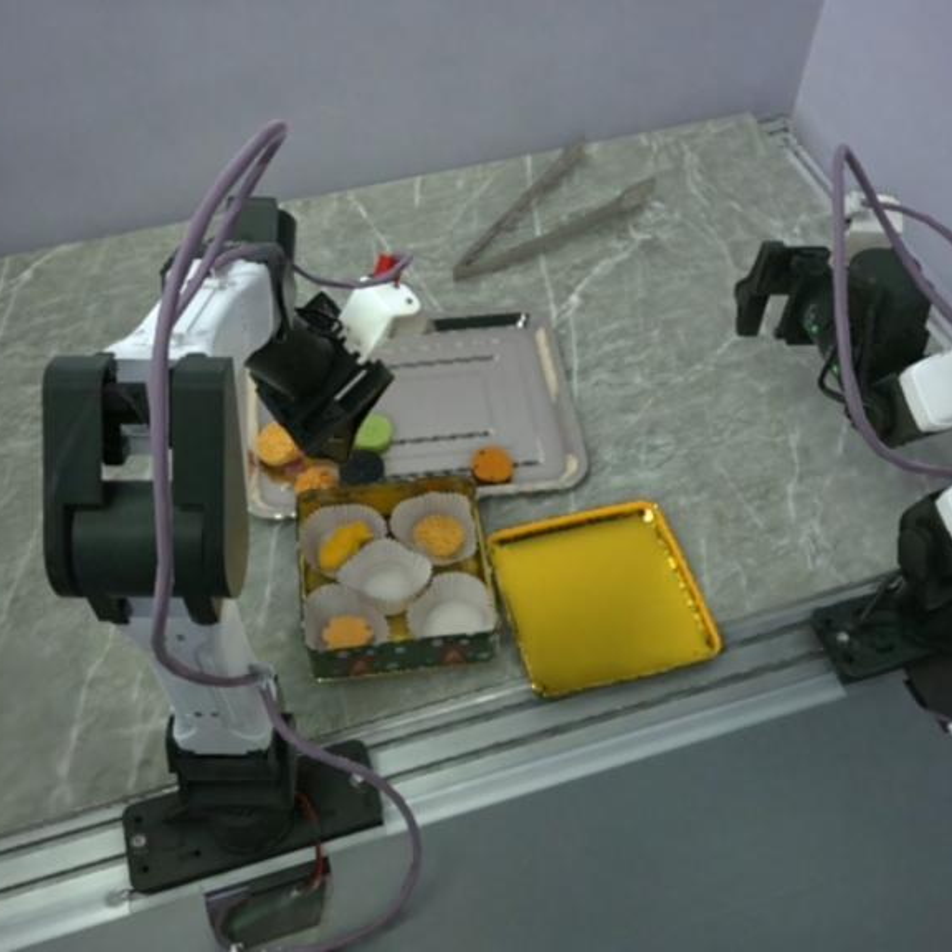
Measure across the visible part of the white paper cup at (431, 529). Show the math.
Real size ≈ 7.7 cm
Opposite edges: (396, 538), (474, 519)
Size in the image = √((474 - 396)² + (538 - 519)²) = 80 px
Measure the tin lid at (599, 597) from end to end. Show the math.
Real size ≈ 18.0 cm
Opposite edges: (507, 620), (690, 575)
Size in the image = √((690 - 507)² + (620 - 575)²) = 188 px
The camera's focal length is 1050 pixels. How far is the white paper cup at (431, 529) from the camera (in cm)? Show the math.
Depth = focal length · real size / size in the image = 1050 · 7.7 / 80 = 101.1 cm
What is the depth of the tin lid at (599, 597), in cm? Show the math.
Depth = focal length · real size / size in the image = 1050 · 18.0 / 188 = 100.5 cm
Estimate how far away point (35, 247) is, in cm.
125.9
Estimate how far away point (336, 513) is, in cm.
100.5
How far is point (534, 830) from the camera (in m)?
0.84
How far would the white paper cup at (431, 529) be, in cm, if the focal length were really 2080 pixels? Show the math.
Depth = focal length · real size / size in the image = 2080 · 7.7 / 80 = 200.2 cm
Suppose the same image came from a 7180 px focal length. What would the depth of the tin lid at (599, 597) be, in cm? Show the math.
Depth = focal length · real size / size in the image = 7180 · 18.0 / 188 = 687.4 cm
